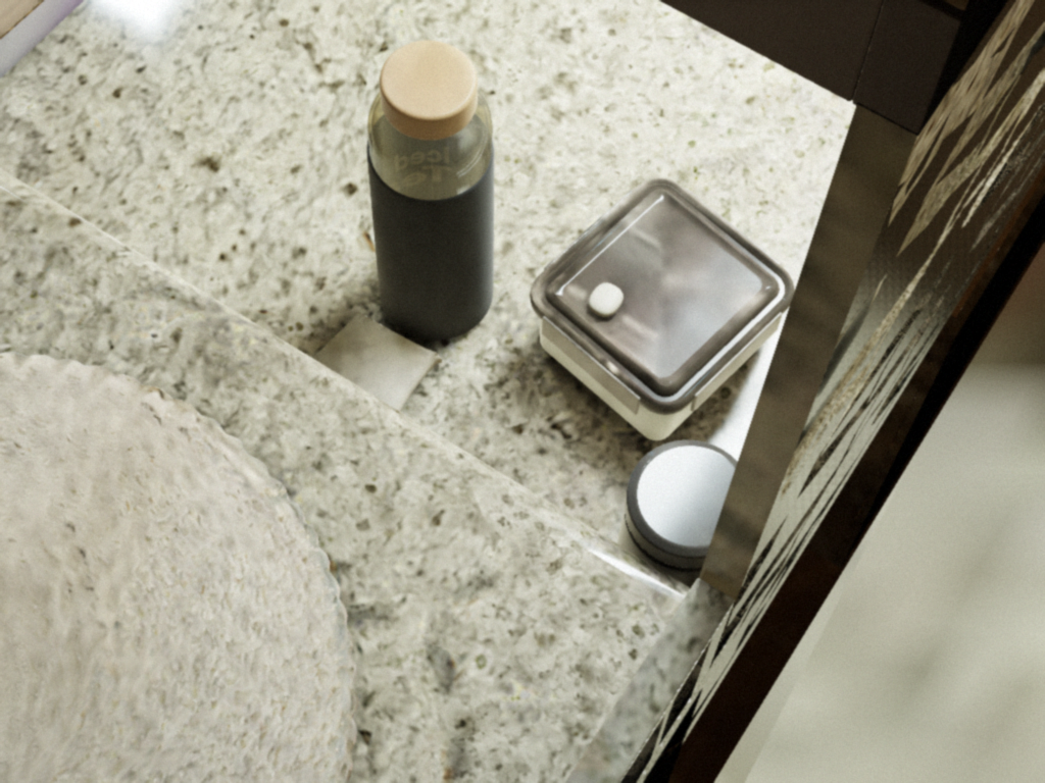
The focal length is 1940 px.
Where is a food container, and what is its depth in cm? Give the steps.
Location: (678, 318)
Opposite edges: (579, 379), (733, 225)
Span in pixels = √((733 − 579)² + (379 − 225)²) = 218 px
Real span ≈ 12.9 cm
Depth = focal length × real span ÷ span in pixels = 1940 × 12.9 ÷ 218 = 114.8 cm
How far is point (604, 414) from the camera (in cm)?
117.1
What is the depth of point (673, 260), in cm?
113.8
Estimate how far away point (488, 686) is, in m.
0.97
